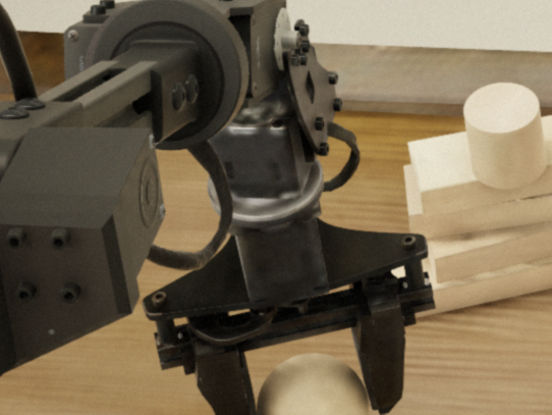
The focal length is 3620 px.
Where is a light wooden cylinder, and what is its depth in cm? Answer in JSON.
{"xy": [510, 164], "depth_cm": 138.8}
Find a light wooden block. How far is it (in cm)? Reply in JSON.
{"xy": [548, 238], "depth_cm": 142.2}
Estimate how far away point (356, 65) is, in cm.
155.0
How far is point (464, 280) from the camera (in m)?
1.423
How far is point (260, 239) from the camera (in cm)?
125.7
